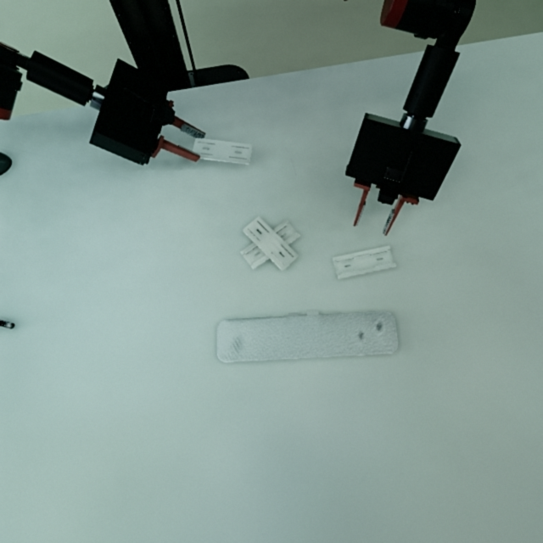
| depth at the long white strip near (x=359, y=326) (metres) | 0.632 |
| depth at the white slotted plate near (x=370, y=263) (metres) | 0.670 |
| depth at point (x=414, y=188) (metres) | 0.560 |
